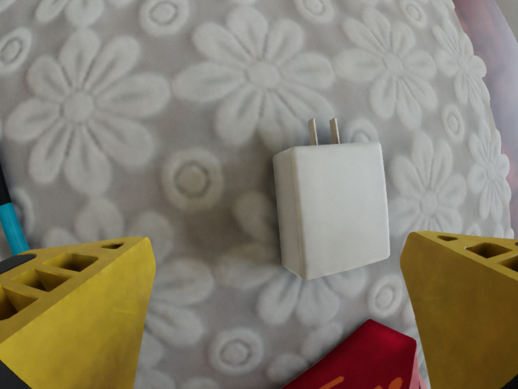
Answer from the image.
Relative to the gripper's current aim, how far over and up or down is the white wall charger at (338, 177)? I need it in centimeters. 3.0cm right and 0.2cm up.
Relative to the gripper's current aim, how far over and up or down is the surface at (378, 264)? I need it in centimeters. 6.9cm right and 6.2cm down.
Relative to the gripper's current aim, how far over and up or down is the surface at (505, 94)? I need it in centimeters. 26.4cm right and 3.5cm up.
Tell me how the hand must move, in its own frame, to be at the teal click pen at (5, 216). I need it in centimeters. It's 13.3cm left, 1.0cm down and 2.1cm forward.
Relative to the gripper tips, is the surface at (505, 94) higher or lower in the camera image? In the camera image, the surface at (505, 94) appears higher than the gripper tips.
